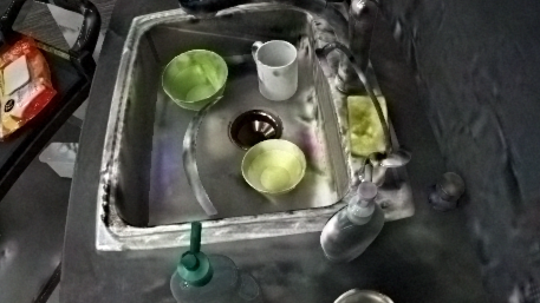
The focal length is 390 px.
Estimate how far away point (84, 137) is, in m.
0.614
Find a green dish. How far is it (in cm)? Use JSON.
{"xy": [199, 71], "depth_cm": 80.4}
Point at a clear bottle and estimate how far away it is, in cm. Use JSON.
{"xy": [215, 301], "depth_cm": 32.9}
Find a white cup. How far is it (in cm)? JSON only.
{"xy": [284, 81], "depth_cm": 75.8}
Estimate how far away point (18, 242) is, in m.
0.895
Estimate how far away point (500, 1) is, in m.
0.379
